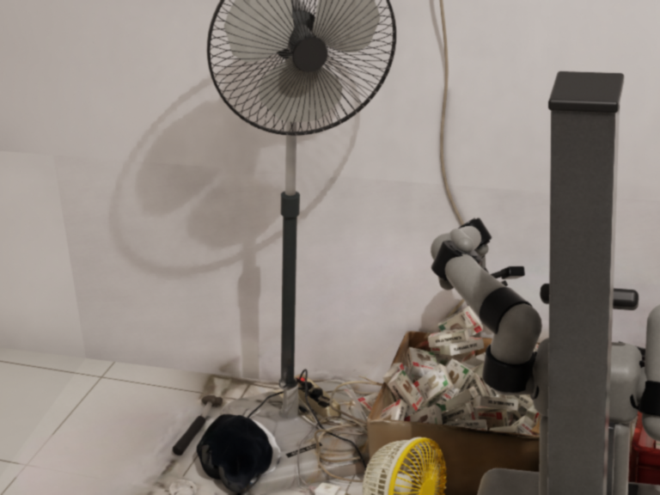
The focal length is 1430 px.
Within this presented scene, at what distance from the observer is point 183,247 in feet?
12.190

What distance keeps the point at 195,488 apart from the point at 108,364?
648 mm

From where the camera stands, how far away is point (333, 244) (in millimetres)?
3575

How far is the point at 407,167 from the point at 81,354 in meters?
1.159

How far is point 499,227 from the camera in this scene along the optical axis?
11.203ft

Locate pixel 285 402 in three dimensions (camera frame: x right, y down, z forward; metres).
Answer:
(-0.110, 0.385, 3.559)

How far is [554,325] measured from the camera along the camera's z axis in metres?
2.492

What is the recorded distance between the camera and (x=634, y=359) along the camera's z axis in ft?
8.889

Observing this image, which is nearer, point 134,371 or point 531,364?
point 531,364

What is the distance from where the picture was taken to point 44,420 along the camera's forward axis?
3737mm

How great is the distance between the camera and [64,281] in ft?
12.752

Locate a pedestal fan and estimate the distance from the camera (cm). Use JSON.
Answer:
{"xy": [303, 32], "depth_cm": 297.2}

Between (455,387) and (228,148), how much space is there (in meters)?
0.807

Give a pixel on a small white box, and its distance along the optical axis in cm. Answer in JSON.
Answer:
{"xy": [470, 318], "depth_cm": 352.6}

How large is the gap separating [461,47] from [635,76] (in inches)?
15.32

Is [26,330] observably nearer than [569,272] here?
No

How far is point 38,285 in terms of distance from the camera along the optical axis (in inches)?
154.37

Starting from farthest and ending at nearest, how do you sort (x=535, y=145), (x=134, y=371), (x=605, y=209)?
(x=134, y=371) → (x=535, y=145) → (x=605, y=209)

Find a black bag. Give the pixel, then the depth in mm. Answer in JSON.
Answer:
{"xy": [242, 460], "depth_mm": 3406}

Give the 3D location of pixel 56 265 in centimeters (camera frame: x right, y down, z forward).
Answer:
(-74.1, 5.0, 387.0)
